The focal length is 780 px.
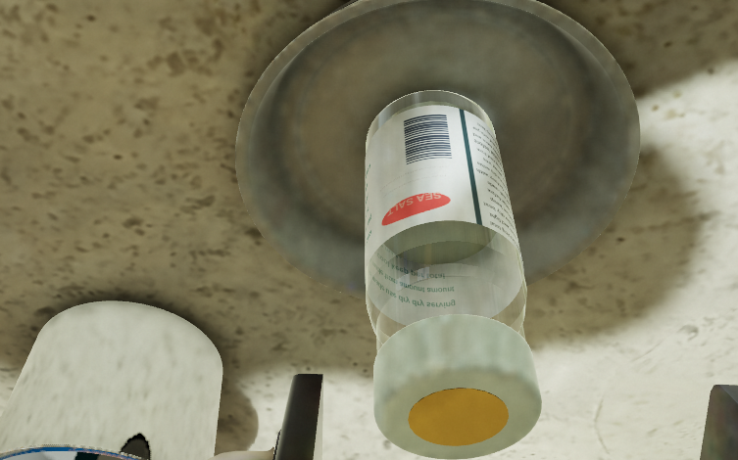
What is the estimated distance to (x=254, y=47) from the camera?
0.262 meters

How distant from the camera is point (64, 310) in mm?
351

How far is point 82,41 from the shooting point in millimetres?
260

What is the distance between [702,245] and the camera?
32.6 cm

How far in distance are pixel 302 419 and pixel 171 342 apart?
0.214 metres

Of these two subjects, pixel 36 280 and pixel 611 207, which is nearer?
pixel 611 207

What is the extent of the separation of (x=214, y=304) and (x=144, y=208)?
60mm

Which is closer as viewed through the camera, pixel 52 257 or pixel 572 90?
pixel 572 90

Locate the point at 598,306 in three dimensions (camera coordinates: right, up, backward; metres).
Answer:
(0.103, -0.034, -0.351)

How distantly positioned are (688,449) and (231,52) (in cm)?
33.2

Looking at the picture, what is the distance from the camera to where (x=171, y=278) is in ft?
1.107

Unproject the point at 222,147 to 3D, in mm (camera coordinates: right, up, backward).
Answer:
(-54, 31, -290)

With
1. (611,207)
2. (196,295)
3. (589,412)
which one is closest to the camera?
(611,207)

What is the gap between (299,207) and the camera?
0.297 m

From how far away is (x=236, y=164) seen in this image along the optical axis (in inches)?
10.25

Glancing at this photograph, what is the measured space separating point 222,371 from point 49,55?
0.178 metres

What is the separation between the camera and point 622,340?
0.367 m
